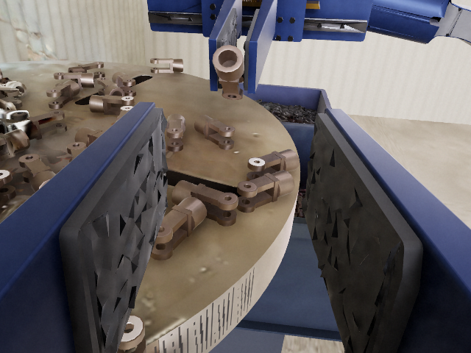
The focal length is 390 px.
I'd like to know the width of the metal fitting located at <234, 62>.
1.2 cm
